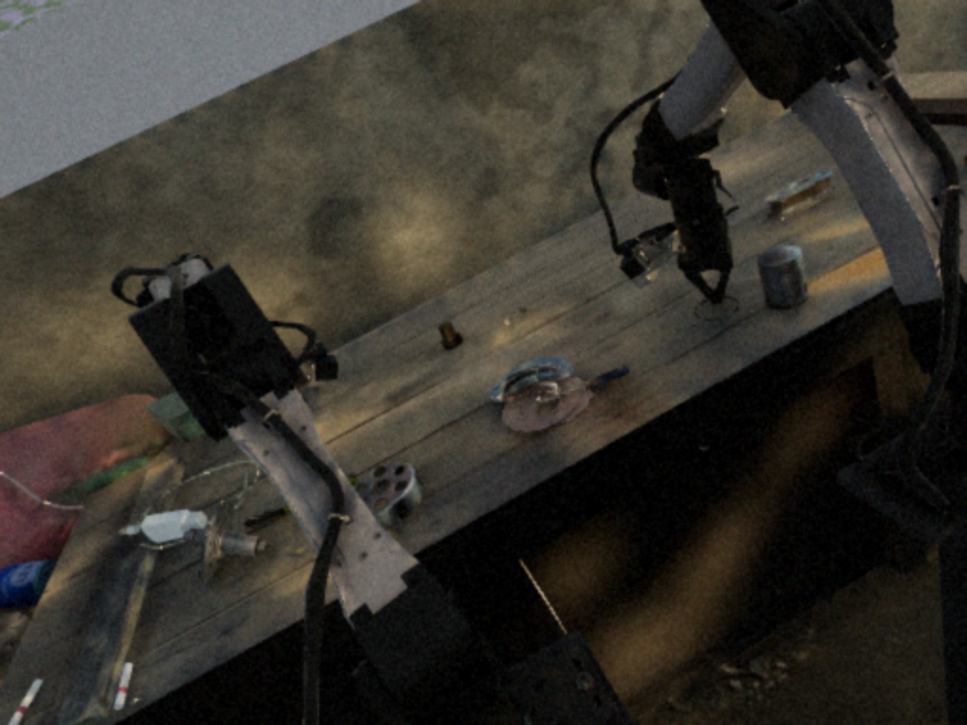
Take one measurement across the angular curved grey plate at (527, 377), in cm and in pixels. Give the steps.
Real span: about 12.2 cm
Opposite edges: (489, 392), (570, 362)
Apparent span = sqrt((570 - 489)^2 + (392 - 362)^2) = 86 px
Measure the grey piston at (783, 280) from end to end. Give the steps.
Real span: about 8.2 cm
Opposite edges: (778, 247), (788, 309)
Apparent span = sqrt((788 - 778)^2 + (309 - 247)^2) = 63 px
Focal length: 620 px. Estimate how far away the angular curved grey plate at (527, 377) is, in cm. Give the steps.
Depth = focal length * real span / apparent span = 620 * 12.2 / 86 = 88.0 cm
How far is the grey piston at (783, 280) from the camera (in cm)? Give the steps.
Depth = focal length * real span / apparent span = 620 * 8.2 / 63 = 80.7 cm
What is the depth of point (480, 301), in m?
1.24
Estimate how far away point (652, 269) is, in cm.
85.8
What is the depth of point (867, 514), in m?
1.00
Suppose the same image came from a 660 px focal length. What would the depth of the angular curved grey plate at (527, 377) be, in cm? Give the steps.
Depth = focal length * real span / apparent span = 660 * 12.2 / 86 = 93.6 cm
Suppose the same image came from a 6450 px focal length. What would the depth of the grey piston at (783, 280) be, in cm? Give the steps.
Depth = focal length * real span / apparent span = 6450 * 8.2 / 63 = 839.5 cm
